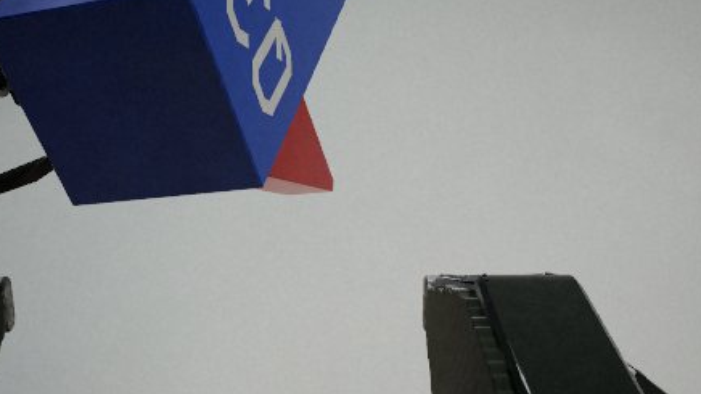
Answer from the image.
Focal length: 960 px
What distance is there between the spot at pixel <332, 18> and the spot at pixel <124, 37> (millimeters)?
53 mm
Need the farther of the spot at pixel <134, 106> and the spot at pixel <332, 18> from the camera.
the spot at pixel <332, 18>
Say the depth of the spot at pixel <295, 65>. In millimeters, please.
145 mm
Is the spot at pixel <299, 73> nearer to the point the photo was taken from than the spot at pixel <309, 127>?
yep
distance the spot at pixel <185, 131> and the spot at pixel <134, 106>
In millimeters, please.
7 mm
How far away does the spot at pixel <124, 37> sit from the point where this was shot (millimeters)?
119 mm
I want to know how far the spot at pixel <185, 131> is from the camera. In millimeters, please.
126 mm
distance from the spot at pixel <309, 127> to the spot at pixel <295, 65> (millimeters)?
35 mm
